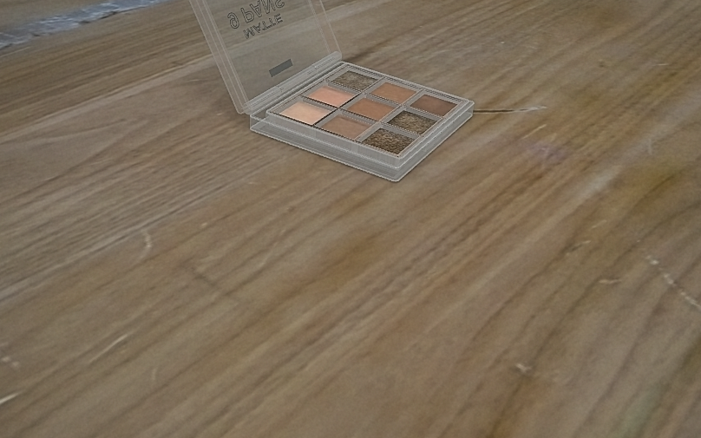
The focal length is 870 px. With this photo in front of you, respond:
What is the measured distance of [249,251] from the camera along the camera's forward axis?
0.274 m

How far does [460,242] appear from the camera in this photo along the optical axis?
0.285m

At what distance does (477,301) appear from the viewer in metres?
0.260

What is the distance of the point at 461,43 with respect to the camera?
1.402 feet

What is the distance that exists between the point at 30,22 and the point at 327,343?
0.258 m

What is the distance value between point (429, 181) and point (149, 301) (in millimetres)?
113

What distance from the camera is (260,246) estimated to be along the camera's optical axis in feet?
0.906

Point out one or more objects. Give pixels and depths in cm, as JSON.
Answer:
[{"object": "eyeshadow palette", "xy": [310, 90], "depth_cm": 35.4}]

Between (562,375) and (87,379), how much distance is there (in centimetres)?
12.5

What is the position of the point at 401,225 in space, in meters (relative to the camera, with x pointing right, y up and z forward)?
(0.017, -0.002, 0.291)

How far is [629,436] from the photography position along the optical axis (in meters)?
0.218

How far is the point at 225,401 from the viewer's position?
221 mm

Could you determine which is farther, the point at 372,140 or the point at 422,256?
the point at 372,140

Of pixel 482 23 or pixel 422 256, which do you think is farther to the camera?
pixel 482 23

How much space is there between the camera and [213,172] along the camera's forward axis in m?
0.312

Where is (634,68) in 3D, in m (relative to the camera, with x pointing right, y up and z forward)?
(0.138, 0.073, 0.416)

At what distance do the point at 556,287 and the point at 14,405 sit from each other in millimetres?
156
